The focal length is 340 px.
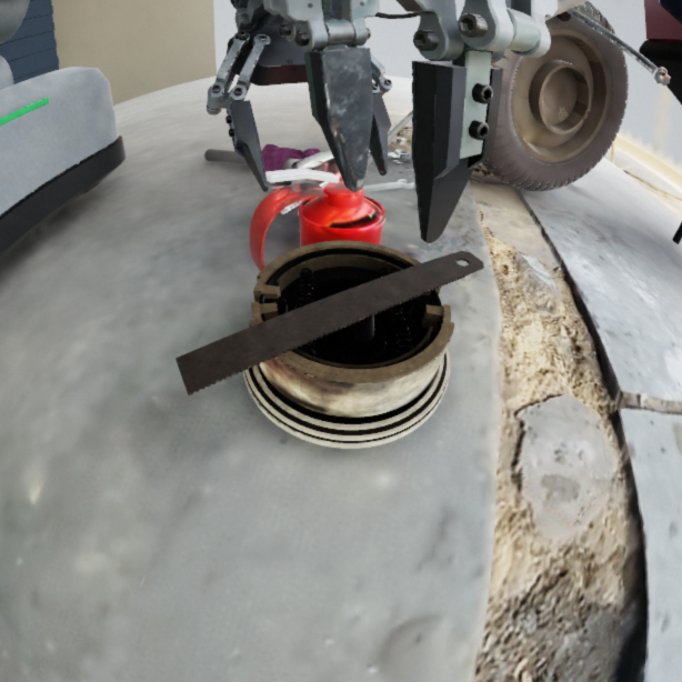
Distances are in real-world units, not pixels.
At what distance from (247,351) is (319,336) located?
0.126 feet

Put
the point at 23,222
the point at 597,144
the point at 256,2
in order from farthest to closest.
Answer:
the point at 597,144 > the point at 23,222 > the point at 256,2

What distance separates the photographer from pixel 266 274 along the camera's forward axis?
213 mm

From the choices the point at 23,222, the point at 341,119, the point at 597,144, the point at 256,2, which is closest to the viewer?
the point at 341,119

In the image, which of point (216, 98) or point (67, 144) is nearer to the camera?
point (216, 98)

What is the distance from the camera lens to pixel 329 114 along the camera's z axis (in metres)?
0.102

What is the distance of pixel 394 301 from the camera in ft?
0.650

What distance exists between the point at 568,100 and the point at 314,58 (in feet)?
2.183

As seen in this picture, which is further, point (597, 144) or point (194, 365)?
point (597, 144)

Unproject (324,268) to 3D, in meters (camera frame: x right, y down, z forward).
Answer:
(-0.012, -0.054, 0.246)

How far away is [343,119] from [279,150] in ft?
1.510

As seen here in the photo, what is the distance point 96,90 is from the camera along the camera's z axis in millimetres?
329

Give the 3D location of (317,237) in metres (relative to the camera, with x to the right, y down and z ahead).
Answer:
(-0.021, -0.093, 0.294)

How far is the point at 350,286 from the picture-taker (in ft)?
0.879

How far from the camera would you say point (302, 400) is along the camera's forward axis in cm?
18.5

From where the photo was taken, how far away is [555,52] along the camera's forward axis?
13.69 inches

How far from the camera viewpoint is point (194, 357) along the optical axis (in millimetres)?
163

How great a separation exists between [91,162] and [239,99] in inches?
16.59

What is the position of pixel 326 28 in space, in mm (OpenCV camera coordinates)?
(-5, -104, 79)

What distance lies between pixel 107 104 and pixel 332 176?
468 millimetres

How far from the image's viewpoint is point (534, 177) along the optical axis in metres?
0.511

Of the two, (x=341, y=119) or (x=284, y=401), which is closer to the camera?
(x=341, y=119)

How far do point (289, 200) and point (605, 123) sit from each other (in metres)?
0.681
